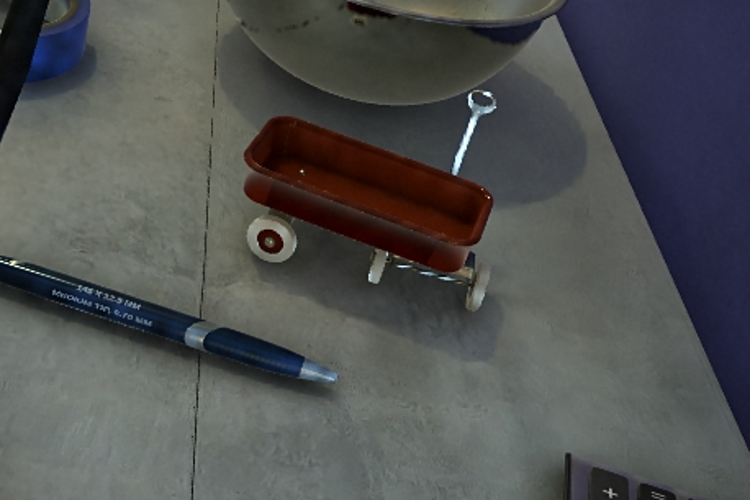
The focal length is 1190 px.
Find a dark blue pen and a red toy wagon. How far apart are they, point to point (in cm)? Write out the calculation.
Dark blue pen: pixel (234, 343), depth ≈ 43.5 cm
Red toy wagon: pixel (362, 184), depth ≈ 51.2 cm
Difference in the image plane ≈ 8.2 cm
Depth difference = 51.2 − 43.5 = 7.7 cm
Distance = √(difference in the image plane² + depth difference²) = √(8.2² + 7.7²) = 11.2 cm
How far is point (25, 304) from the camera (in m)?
0.440
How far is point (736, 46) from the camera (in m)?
0.567
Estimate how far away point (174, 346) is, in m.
0.441
